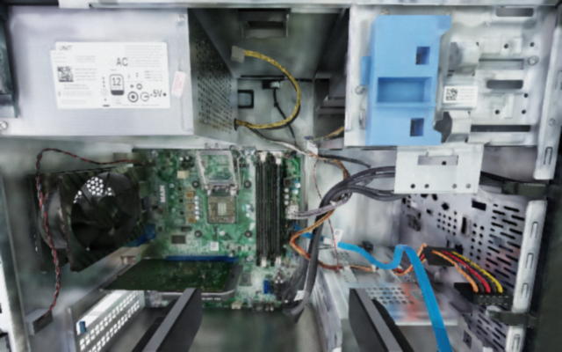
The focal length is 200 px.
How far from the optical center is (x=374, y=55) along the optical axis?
123 mm

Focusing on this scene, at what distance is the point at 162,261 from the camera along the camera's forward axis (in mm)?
289

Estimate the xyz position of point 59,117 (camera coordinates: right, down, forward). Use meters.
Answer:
(-0.155, -0.041, 0.138)

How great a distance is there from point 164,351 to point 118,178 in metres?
0.229

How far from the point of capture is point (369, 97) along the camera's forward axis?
5.13 inches

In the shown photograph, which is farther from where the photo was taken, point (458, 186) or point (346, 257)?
point (346, 257)

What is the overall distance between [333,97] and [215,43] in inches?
4.89

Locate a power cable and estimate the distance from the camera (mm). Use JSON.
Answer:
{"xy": [479, 291], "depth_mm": 124}

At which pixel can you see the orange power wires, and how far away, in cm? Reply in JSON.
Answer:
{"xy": [325, 217], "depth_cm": 24.1}

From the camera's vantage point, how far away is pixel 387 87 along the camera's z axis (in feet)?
0.431

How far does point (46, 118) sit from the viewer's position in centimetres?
13.8

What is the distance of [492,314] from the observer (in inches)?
6.01

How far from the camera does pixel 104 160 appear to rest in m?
0.244

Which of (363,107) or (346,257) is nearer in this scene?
(363,107)

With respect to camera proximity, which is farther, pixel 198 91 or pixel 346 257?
pixel 346 257

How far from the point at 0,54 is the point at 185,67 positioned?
0.117 metres

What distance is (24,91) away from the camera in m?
0.136

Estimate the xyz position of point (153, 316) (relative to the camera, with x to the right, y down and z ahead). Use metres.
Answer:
(-0.191, 0.209, 0.297)

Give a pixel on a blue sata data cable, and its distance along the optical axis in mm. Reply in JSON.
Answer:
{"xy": [442, 345], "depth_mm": 119}

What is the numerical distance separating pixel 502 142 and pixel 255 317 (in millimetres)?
340
